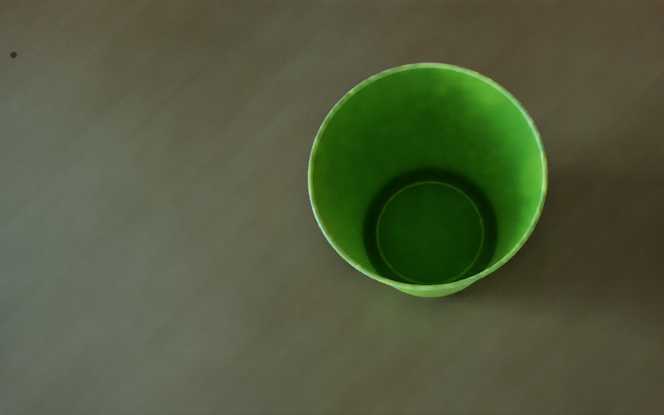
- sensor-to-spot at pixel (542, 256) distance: 33 cm.
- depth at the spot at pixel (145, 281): 35 cm.
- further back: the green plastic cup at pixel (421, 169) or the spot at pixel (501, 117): The green plastic cup at pixel (421, 169).
